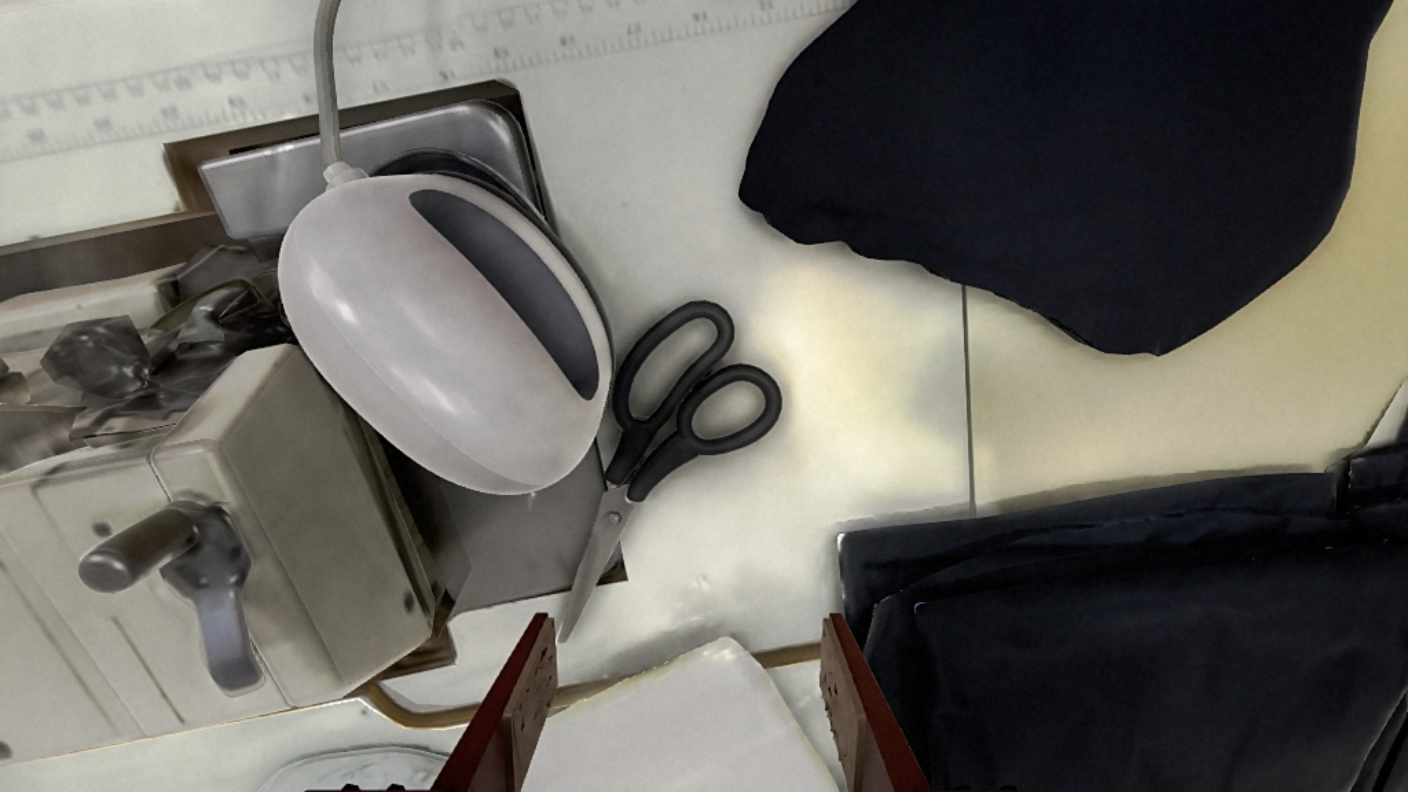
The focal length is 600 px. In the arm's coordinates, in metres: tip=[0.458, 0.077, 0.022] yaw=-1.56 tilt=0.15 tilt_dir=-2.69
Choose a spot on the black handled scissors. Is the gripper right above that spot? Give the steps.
Black handled scissors: pixel (600, 549)
Going straight down, the gripper lands at: (678, 466)
Error right in the picture ≈ -0.039 m
Error up in the picture ≈ -0.039 m
Picture right, in the arm's axes = (cos(yaw), sin(yaw)) = (cos(-1.56), sin(-1.56)) = (0.011, -1.000)
Picture up, in the arm's axes = (-sin(yaw), cos(yaw)) = (1.000, 0.011)
Move = error right × picture right + error up × picture up = -0.039 × (0.011, -1.000) + (-0.039) × (1.000, 0.011) = (-0.039, 0.039) m
Goal = tip + move = (0.458, 0.077) + (-0.039, 0.039) = (0.419, 0.116) m
Length of the move = √((-0.039)² + 0.039²) = 0.055 m
Lined up (within 0.02 m)? 0.055 ≥ 0.02, so no
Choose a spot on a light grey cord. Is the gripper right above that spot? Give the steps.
Light grey cord: pixel (323, 36)
Going straight down, the gripper lands at: (678, 466)
Error right in the picture ≈ -0.106 m
Error up in the picture ≈ 0.169 m
Picture right, in the arm's axes = (cos(yaw), sin(yaw)) = (cos(-1.56), sin(-1.56)) = (0.011, -1.000)
Picture up, in the arm's axes = (-sin(yaw), cos(yaw)) = (1.000, 0.011)
Move = error right × picture right + error up × picture up = -0.106 × (0.011, -1.000) + 0.169 × (1.000, 0.011) = (0.168, 0.108) m
Goal = tip + move = (0.458, 0.077) + (0.168, 0.108) = (0.626, 0.185) m
Length of the move = √(0.168² + 0.108²) = 0.200 m
Lined up (within 0.02 m)? 0.200 ≥ 0.02, so no
